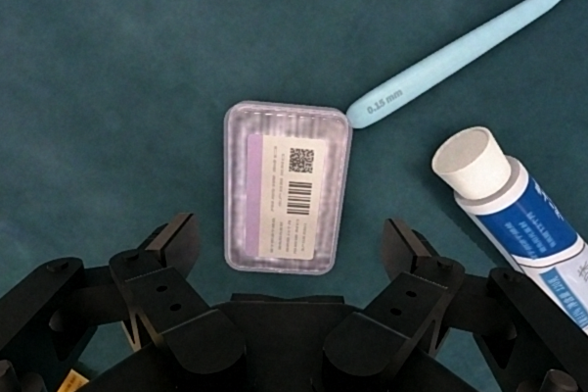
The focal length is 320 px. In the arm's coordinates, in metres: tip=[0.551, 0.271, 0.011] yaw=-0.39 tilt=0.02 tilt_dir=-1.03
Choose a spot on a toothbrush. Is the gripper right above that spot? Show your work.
Toothbrush: at (454, 62)
Where the gripper would land: (291, 212)
Gap right in the image: about 0.083 m
Gap up in the image: about 0.077 m
Image right, in the arm's axes = (cos(yaw), sin(yaw)) = (cos(-0.39), sin(-0.39)) = (0.925, -0.380)
Image up, in the arm's axes = (-sin(yaw), cos(yaw)) = (0.380, 0.925)
Move = gap right * image right + gap up * image up = 0.083 * (0.925, -0.380) + 0.077 * (0.380, 0.925) = (0.106, 0.040) m
Target = tip + move = (0.551, 0.271) + (0.106, 0.040) = (0.657, 0.311) m
Length of the move = sqrt(0.106^2 + 0.040^2) = 0.113 m
Lined up (within 0.02 m)? 0.113 >= 0.02, so no
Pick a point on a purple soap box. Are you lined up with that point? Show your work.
Purple soap box: at (294, 177)
Where the gripper would land: (291, 212)
Gap right in the image: about 0.001 m
Gap up in the image: about 0.019 m
Image right, in the arm's axes = (cos(yaw), sin(yaw)) = (cos(-0.39), sin(-0.39)) = (0.925, -0.380)
Image up, in the arm's axes = (-sin(yaw), cos(yaw)) = (0.380, 0.925)
Move = gap right * image right + gap up * image up = 0.001 * (0.925, -0.380) + 0.019 * (0.380, 0.925) = (0.008, 0.017) m
Target = tip + move = (0.551, 0.271) + (0.008, 0.017) = (0.559, 0.288) m
Length of the move = sqrt(0.008^2 + 0.017^2) = 0.019 m
Lined up (within 0.02 m)? 0.019 < 0.02, so yes
